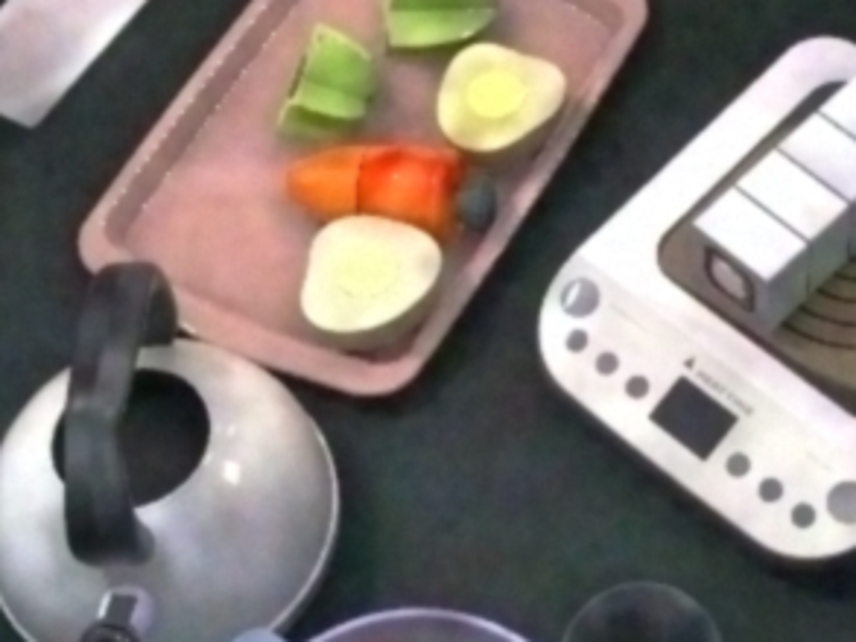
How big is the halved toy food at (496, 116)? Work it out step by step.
Physical span ~ 4.9 cm
Endpoints: (479, 169), (517, 52)
Apparent span = sqrt((517 - 479)**2 + (169 - 52)**2) = 123 px
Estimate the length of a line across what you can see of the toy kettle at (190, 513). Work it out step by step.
Physical span ~ 11.9 cm
Endpoints: (17, 417), (320, 585)
Apparent span = sqrt((320 - 17)**2 + (585 - 417)**2) = 346 px
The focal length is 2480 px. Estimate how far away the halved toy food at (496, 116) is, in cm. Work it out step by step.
Distance = focal length * physical span / apparent span = 2480 * 4.9 / 123 = 98.8 cm
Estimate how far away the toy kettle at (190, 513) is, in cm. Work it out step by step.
Distance = focal length * physical span / apparent span = 2480 * 11.9 / 346 = 85.3 cm
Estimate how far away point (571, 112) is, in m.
0.975
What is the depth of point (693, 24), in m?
1.017
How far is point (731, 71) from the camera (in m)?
1.001
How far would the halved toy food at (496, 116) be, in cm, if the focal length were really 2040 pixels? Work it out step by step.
Distance = focal length * physical span / apparent span = 2040 * 4.9 / 123 = 81.3 cm
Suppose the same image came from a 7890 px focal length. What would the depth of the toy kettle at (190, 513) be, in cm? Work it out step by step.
Distance = focal length * physical span / apparent span = 7890 * 11.9 / 346 = 271.4 cm
